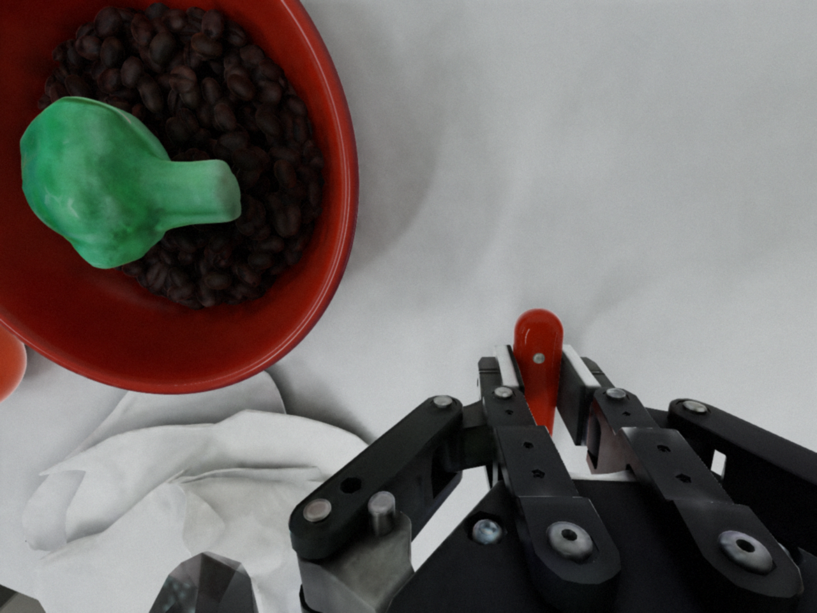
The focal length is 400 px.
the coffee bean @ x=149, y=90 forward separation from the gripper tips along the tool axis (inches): 0.3
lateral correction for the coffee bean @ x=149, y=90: left
